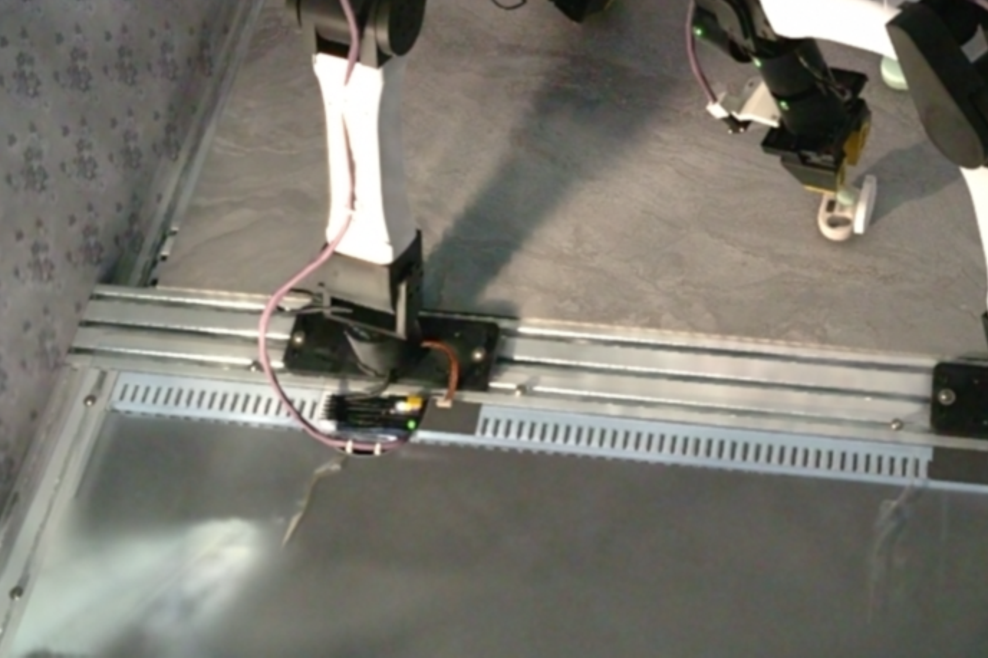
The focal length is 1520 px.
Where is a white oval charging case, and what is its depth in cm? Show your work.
Location: (842, 223)
Edges: (818, 223), (874, 200)
Span in pixels = √((874 - 818)² + (223 - 200)²) = 61 px
Physical span ≈ 6.1 cm
Distance = focal length × physical span / span in pixels = 1520 × 6.1 / 61 = 152.0 cm
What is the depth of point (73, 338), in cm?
147.0
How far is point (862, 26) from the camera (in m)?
1.143
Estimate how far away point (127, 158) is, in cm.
154.1
